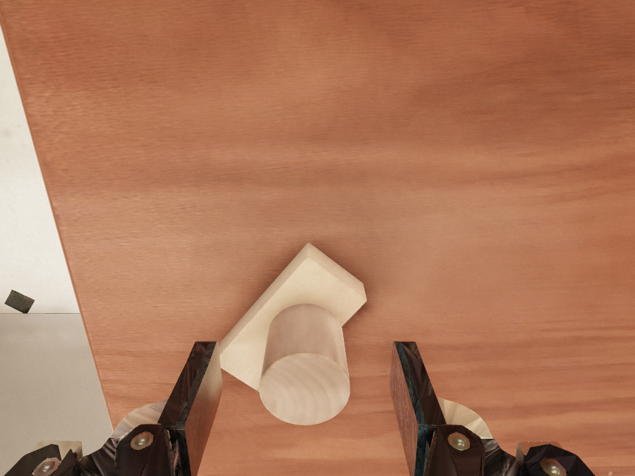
distance from the wooden block seen at (315, 274) to the medium cylinder seen at (314, 378): 3.7 cm
proximity winner the medium cylinder seen at (314, 378) vs the wooden block seen at (315, 274): the medium cylinder
est. distance the point at (226, 235) to the point at (586, 364): 16.6 cm
measured distance the point at (468, 26) to the point at (465, 471): 12.8 cm
